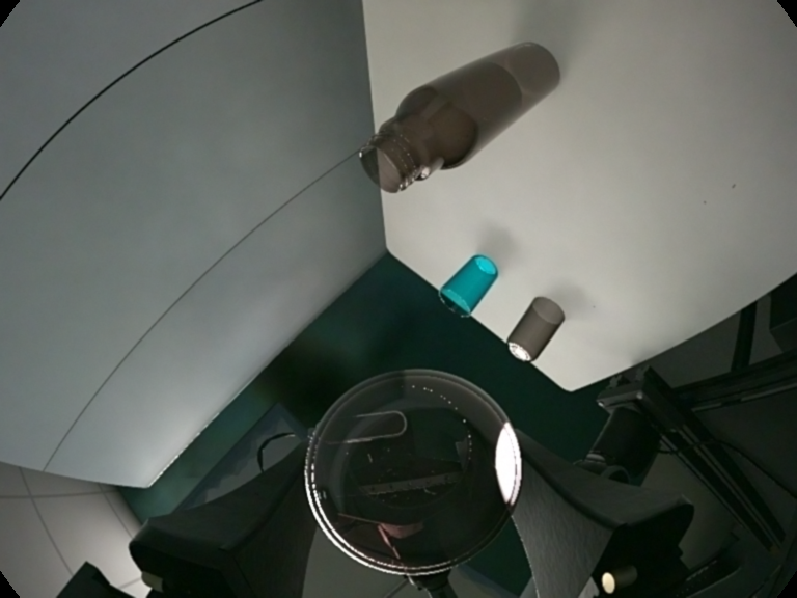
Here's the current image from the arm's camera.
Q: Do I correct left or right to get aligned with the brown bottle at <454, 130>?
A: Right.
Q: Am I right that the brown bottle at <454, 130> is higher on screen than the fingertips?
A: Yes.
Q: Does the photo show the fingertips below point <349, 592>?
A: No.
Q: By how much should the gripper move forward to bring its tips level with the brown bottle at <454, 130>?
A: About 103 mm.
